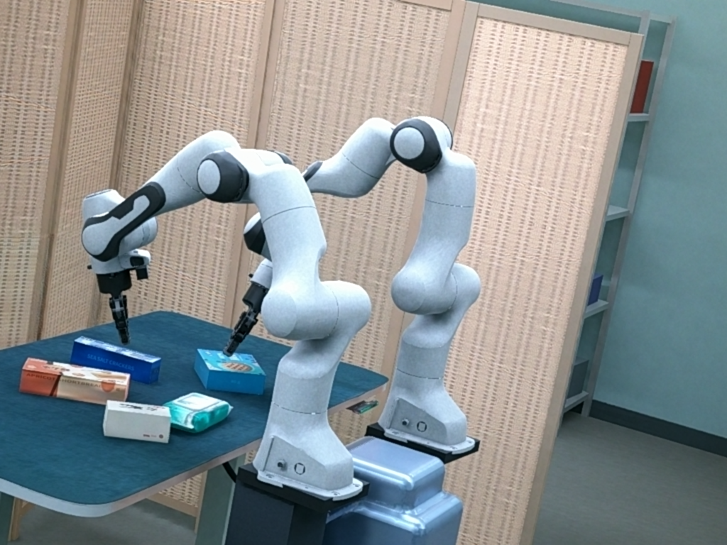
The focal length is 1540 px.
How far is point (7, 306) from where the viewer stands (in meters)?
4.154

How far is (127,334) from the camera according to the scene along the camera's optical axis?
346.8cm

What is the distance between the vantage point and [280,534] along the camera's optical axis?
9.775 feet

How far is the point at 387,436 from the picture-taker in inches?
133.62

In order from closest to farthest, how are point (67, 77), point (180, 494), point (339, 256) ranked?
point (67, 77) → point (339, 256) → point (180, 494)

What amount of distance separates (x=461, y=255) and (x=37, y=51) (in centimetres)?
126.0

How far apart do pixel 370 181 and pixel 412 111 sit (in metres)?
0.882

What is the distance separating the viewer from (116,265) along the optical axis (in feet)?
11.161

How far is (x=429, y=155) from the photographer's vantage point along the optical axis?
10.793 ft

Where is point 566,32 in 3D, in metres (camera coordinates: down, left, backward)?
(-0.631, -0.535, -4.043)

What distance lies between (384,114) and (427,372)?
1105mm

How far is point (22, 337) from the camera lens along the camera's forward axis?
4214 mm

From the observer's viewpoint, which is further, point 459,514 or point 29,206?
point 29,206

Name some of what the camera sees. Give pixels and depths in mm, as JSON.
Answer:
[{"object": "white box", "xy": [132, 419], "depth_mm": 3105}, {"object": "blue cookie box", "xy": [223, 374], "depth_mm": 3557}, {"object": "teal wet wipes pack", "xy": [189, 419], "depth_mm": 3207}, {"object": "long blue cracker box", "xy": [148, 372], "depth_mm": 3503}]

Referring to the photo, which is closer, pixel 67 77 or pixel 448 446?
pixel 448 446

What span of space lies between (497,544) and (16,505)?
136.1 cm

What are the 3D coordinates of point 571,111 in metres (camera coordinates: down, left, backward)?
(-0.427, -0.551, -4.062)

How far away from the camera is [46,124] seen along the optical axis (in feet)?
13.417
